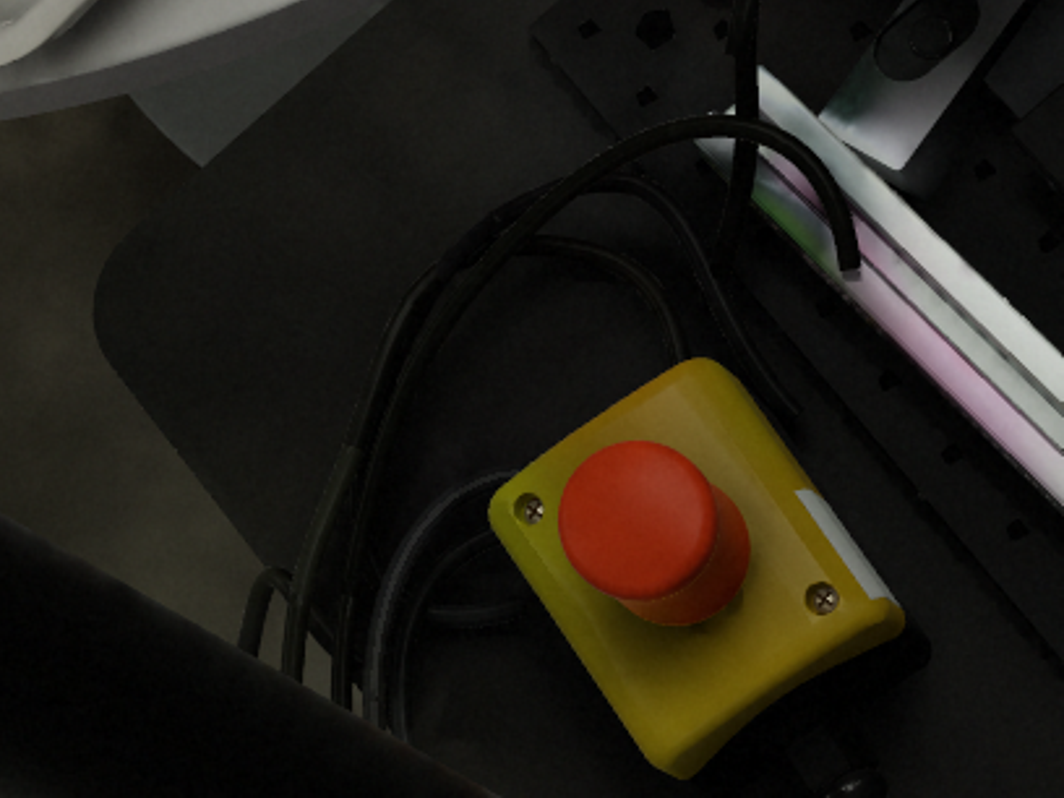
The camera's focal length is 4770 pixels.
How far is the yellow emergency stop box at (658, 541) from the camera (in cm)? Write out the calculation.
Actual size: about 5.0 cm
Edges: (581, 464), (724, 607)
Size in the image = sqrt((724 - 581)^2 + (607 - 464)^2) = 202 px
Distance = focal length * actual size / size in the image = 4770 * 5.0 / 202 = 118.1 cm
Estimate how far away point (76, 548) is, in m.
2.23
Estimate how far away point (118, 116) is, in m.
2.29
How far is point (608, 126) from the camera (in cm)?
122.9
